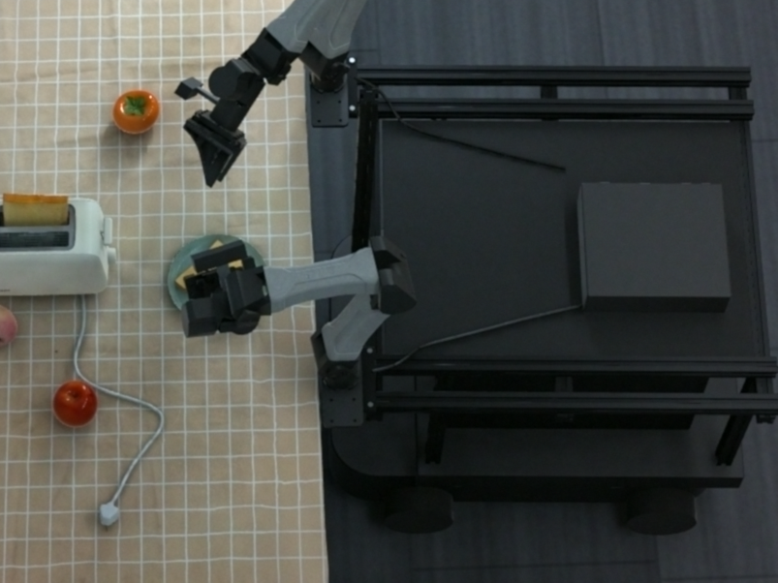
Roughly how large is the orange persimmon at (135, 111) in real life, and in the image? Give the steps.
Actual span ≈ 8.7 cm
Edge pixels: (112, 111), (159, 111)
Span in the image = 159 − 112 = 47 px
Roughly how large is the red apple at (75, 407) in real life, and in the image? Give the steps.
Actual span ≈ 8.1 cm
Edge pixels: (75, 380), (75, 427)
Span in the image = 427 − 380 = 47 px
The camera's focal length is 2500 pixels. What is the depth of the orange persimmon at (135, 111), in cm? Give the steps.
Distance = focal length × actual span / span in the image = 2500 × 8.7 / 47 = 462.8 cm
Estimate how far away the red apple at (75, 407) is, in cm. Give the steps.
Distance = focal length × actual span / span in the image = 2500 × 8.1 / 47 = 430.9 cm
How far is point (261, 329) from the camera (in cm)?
448.5
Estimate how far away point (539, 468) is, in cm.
489.9
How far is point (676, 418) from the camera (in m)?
4.883
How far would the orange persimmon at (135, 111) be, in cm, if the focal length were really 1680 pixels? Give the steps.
Distance = focal length × actual span / span in the image = 1680 × 8.7 / 47 = 311.0 cm
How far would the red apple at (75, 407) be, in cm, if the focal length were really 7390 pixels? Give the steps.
Distance = focal length × actual span / span in the image = 7390 × 8.1 / 47 = 1273.6 cm
